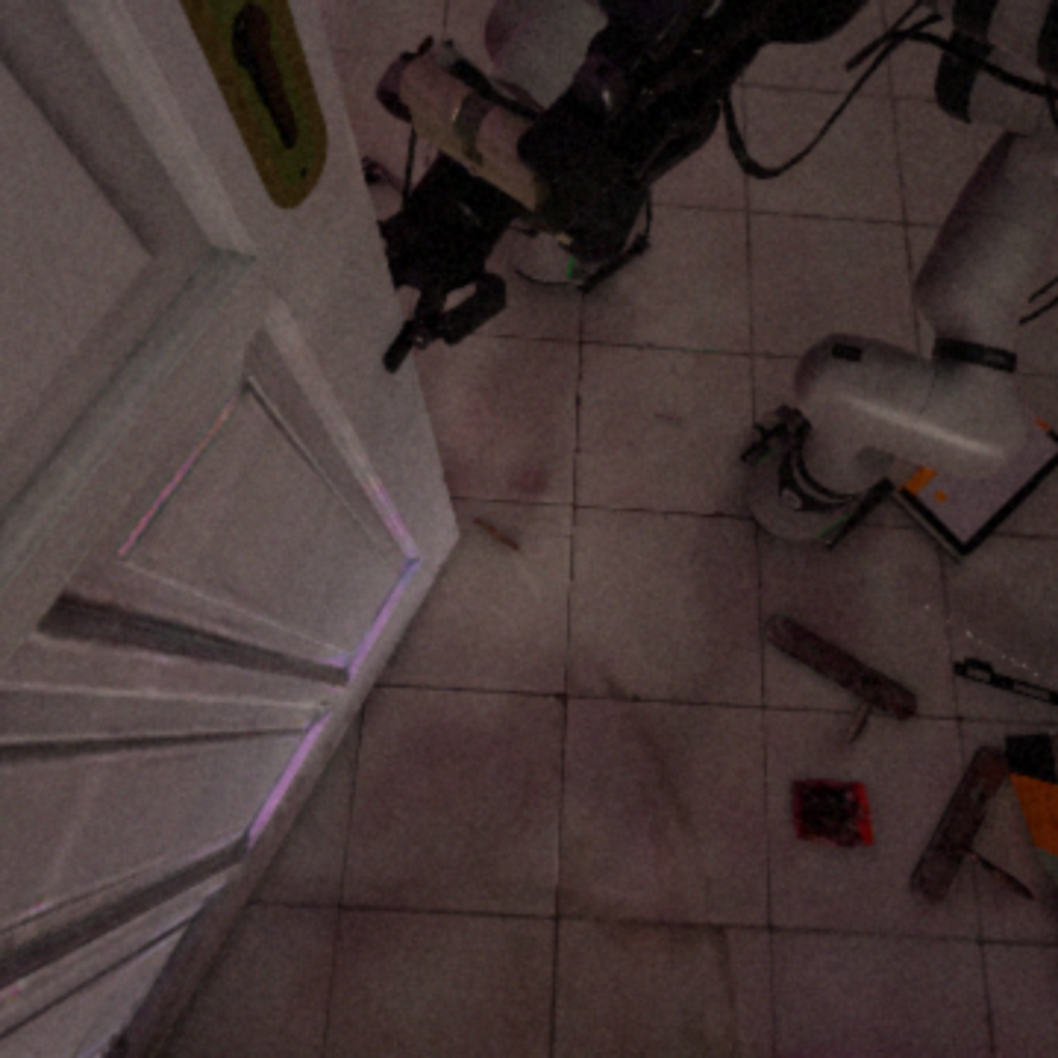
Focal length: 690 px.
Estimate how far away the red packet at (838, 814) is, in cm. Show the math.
Real span ≈ 11.6 cm
Edge pixels: (791, 814), (869, 814)
Apparent span = 869 - 791 = 78 px
Depth = focal length × real span / apparent span = 690 × 11.6 / 78 = 102.6 cm
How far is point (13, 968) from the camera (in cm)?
44.3
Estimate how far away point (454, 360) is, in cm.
118.0
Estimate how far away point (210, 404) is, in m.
0.359
